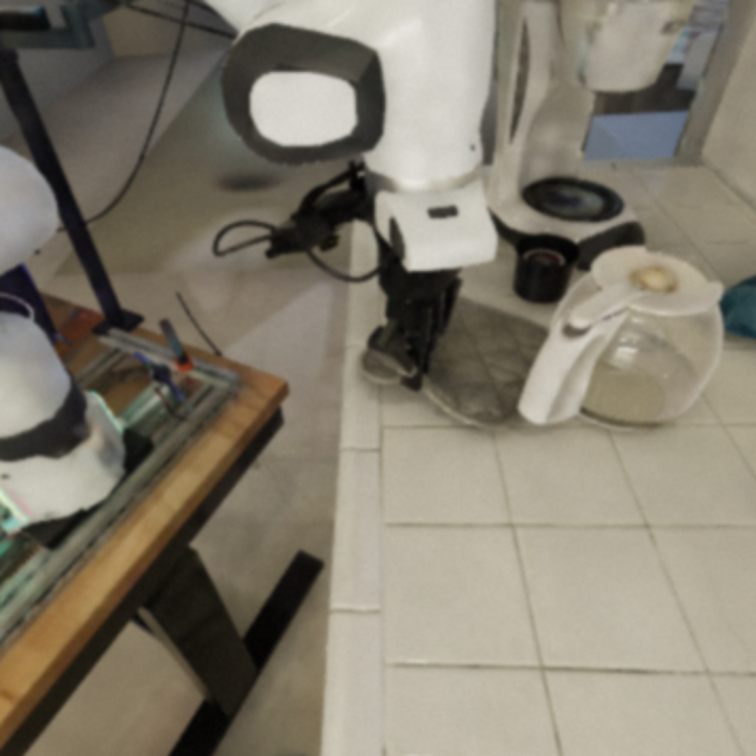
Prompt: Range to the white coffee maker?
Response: Roughly 0.585 m.

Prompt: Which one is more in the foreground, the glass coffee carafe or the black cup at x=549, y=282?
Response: The closer one is the glass coffee carafe.

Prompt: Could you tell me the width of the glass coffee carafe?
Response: About 0.151 m across.

